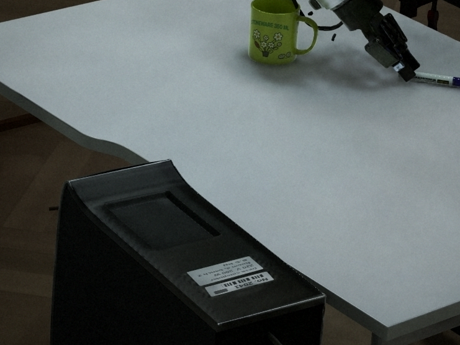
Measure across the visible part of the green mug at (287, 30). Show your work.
Real size ≈ 11.9 cm
Endpoints: (249, 29), (318, 32)
Size in the image = √((318 - 249)² + (32 - 29)²) = 69 px
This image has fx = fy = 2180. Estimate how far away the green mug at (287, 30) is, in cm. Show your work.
Depth = focal length × real size / size in the image = 2180 × 11.9 / 69 = 376.0 cm
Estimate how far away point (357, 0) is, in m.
3.665
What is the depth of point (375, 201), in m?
3.300
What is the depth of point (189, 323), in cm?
282.2
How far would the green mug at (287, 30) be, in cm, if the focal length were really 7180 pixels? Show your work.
Depth = focal length × real size / size in the image = 7180 × 11.9 / 69 = 1238.3 cm
